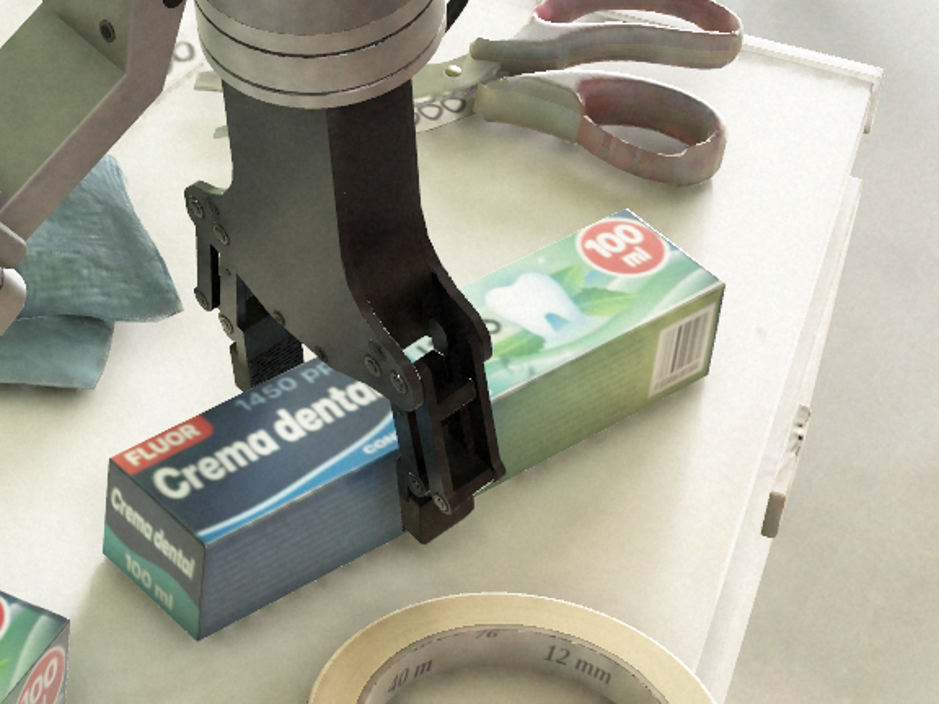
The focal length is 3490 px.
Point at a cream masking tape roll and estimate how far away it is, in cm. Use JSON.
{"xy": [493, 633], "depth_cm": 86.9}
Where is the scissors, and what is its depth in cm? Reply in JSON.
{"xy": [542, 95], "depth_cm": 103.7}
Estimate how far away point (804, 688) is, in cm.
218.2
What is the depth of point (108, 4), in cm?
74.1
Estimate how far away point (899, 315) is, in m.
2.473
